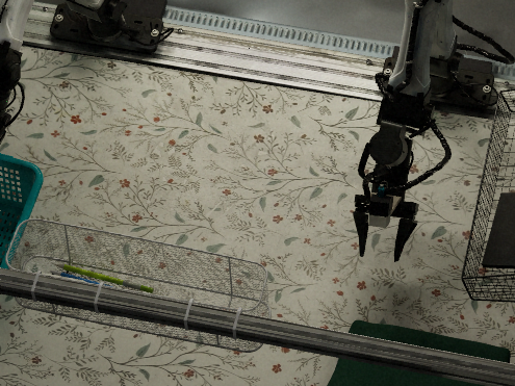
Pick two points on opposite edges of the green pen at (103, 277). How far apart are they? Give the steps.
True size ≈ 16.5 cm
Edge pixels: (54, 264), (153, 291)
Apparent size = √((153 - 54)² + (291 - 264)²) = 103 px
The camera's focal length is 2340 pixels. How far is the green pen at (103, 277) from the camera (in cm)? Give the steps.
Distance from the camera = focal length × true size / apparent size = 2340 × 16.5 / 103 = 374.9 cm
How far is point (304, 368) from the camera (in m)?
3.938
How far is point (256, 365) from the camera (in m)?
3.943
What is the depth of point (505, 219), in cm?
375.8
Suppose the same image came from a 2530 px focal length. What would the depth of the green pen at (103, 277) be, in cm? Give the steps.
Distance from the camera = focal length × true size / apparent size = 2530 × 16.5 / 103 = 405.3 cm
